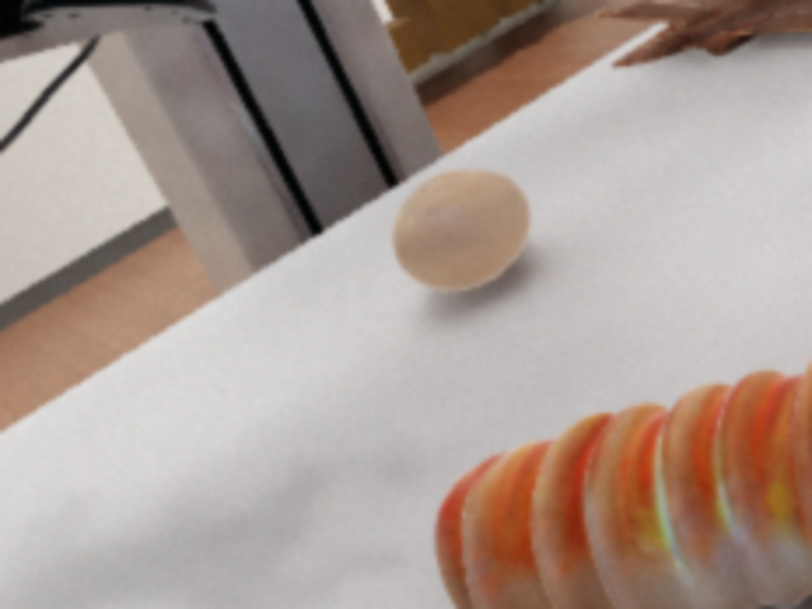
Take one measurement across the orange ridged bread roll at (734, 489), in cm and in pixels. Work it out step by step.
True span ≈ 6.0 cm
Endpoints: (713, 382), (759, 608)
Span in pixels = √((759 - 713)² + (608 - 382)²) = 231 px
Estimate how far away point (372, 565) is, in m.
0.430
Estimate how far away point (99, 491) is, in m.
0.594
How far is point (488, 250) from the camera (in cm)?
58.0
